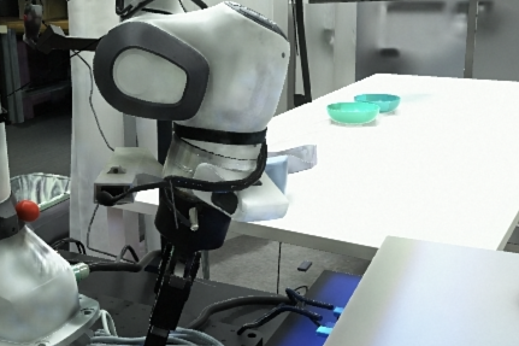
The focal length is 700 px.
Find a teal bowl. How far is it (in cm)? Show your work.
Location: (342, 109)
Opposite edges: (327, 112), (379, 112)
Apparent size = 379 − 327 = 52 px
Actual size ≈ 14.1 cm
Depth = focal length × actual size / apparent size = 700 × 14.1 / 52 = 189.8 cm
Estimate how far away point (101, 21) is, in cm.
185.5
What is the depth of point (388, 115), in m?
2.09
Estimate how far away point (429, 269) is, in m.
0.71
